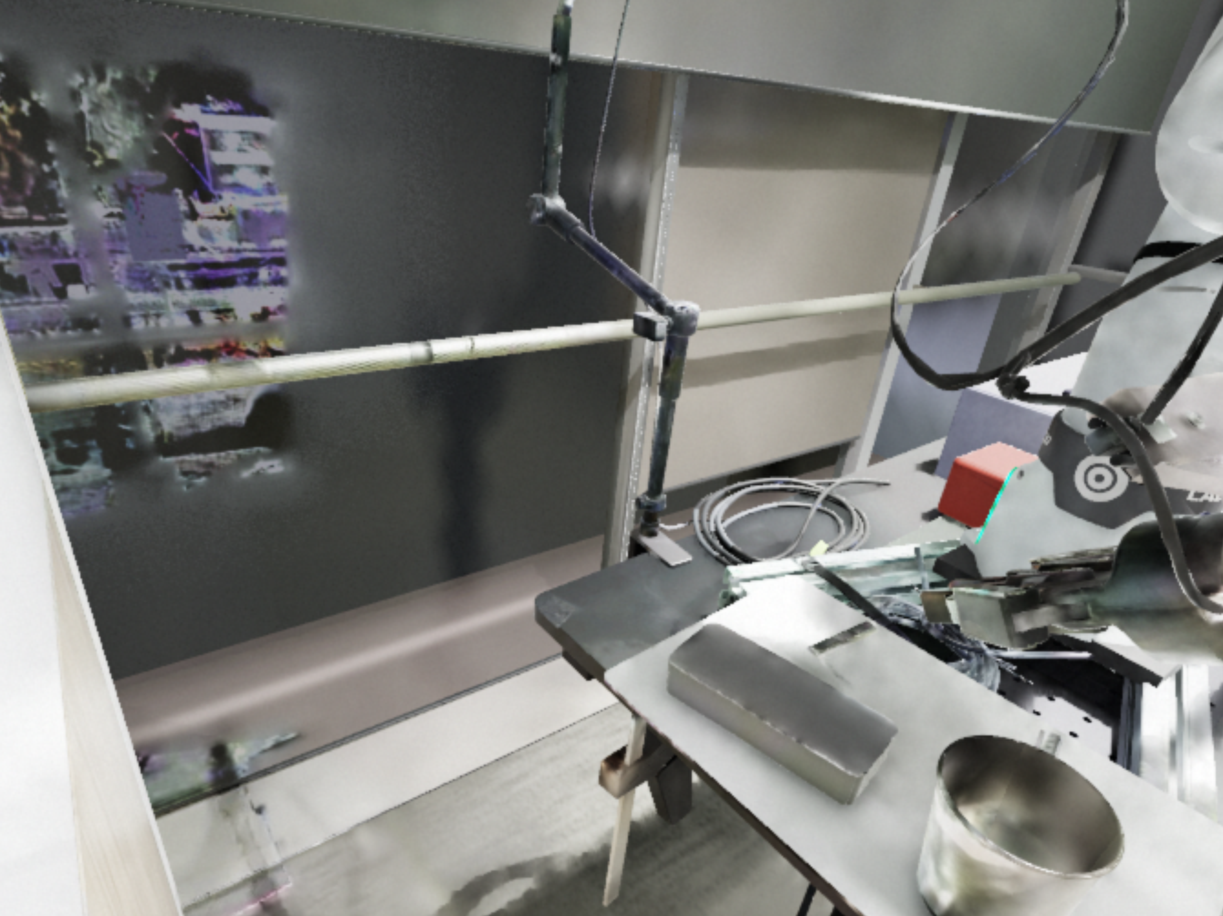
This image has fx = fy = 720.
> Tell which is farther away: the cable coil at pixel <763, 486> or the grey rectangular block at pixel <851, 741>.
(A) the grey rectangular block
(B) the cable coil
B
> how long is the grey rectangular block at pixel <851, 741> actually, not in the image
(A) 7 cm
(B) 25 cm
(C) 13 cm
(D) 50 cm
C
> Is the breadth of the grey rectangular block at pixel <851, 741> smaller than 3 cm?
(A) No
(B) Yes
A
